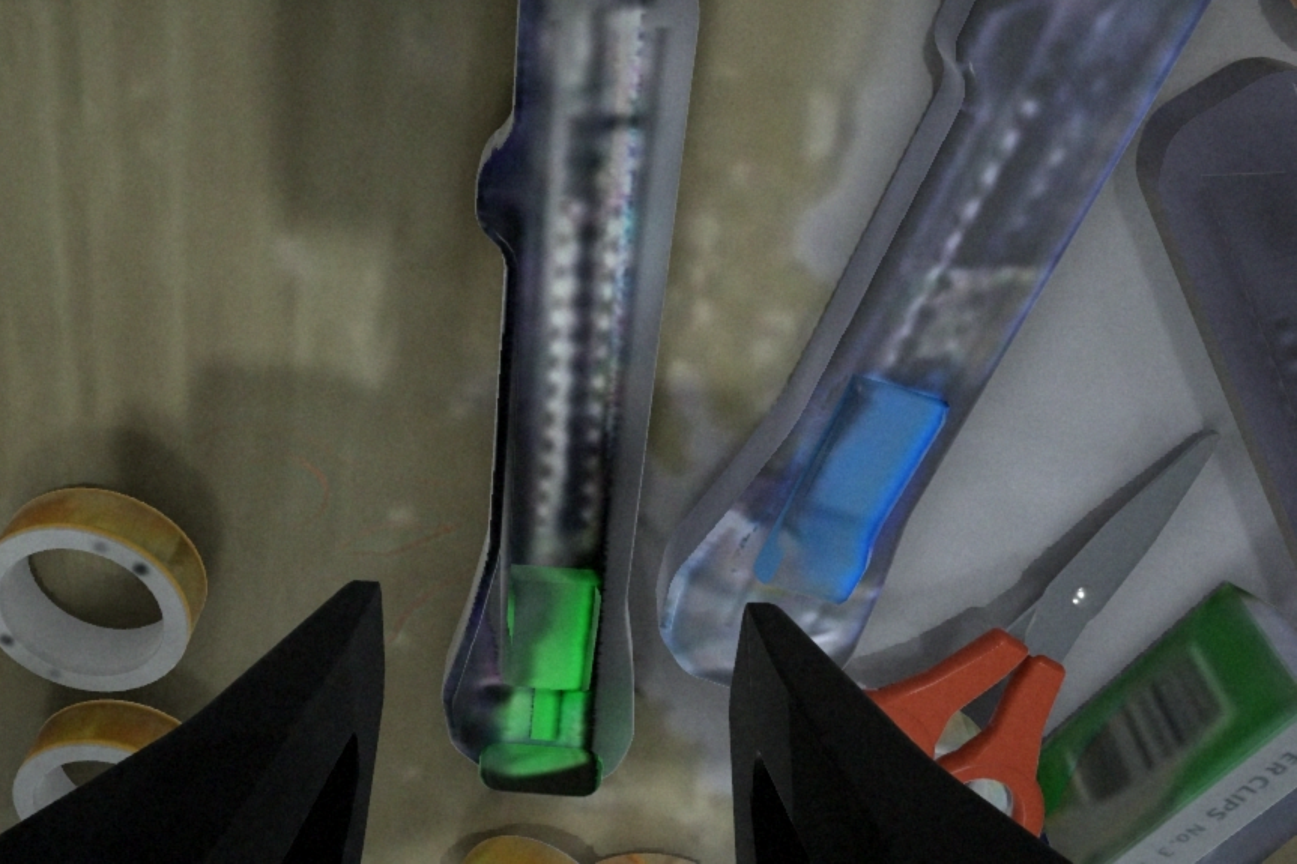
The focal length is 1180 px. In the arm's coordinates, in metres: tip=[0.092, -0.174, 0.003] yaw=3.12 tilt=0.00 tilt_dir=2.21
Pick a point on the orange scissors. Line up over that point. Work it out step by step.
Orange scissors: at (1094, 565)
Where the gripper would land: (569, 361)
Offset right in the picture ≈ 0.084 m
Offset up in the picture ≈ -0.033 m
Picture right, in the arm's axes = (cos(yaw), sin(yaw)) = (cos(3.12), sin(3.12)) = (-1.000, 0.022)
Picture up, in the arm's axes = (-sin(yaw), cos(yaw)) = (-0.022, -1.000)
Move = offset right × picture right + offset up × picture up = 0.084 × (-1.000, 0.022) + (-0.033) × (-0.022, -1.000) = (-0.083, 0.035) m
New position = tip + move = (0.092, -0.174) + (-0.083, 0.035) = (0.009, -0.139) m
Length of the move = √((-0.083)² + 0.035²) = 0.090 m
Lined up before moving (within 0.02 m)? 0.090 ≥ 0.02, so no
